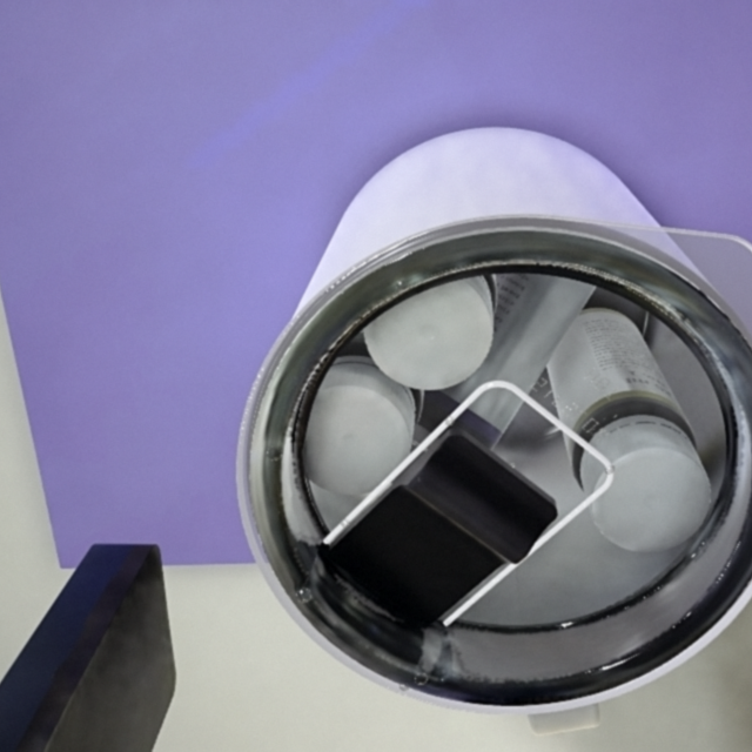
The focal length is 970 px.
1. Still short of the cup lid after the jaws advance 0.04 metres straight ahead?
no
2. Still short of point (507, 26) after the jaws advance 0.089 metres straight ahead?
yes
3. For alignment with the cup lid, what lateral step should the arm take?
Probably 0.005 metres to the right.
